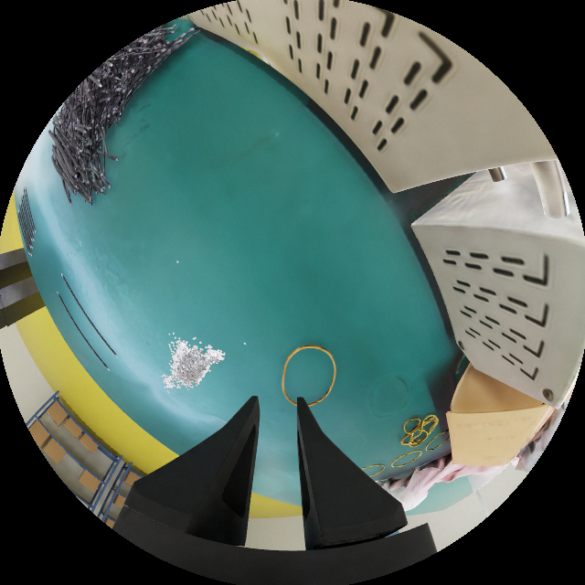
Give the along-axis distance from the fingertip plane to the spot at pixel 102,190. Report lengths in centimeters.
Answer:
2.3 cm.
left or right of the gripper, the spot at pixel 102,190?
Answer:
Going by the photo, left.
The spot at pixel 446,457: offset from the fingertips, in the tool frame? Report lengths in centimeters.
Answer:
You'd move 24.8 cm to the right, 21.4 cm down and 2.1 cm forward.
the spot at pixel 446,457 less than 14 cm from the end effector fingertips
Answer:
No.
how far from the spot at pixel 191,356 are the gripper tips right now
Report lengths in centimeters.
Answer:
About 6.3 cm straight-line.
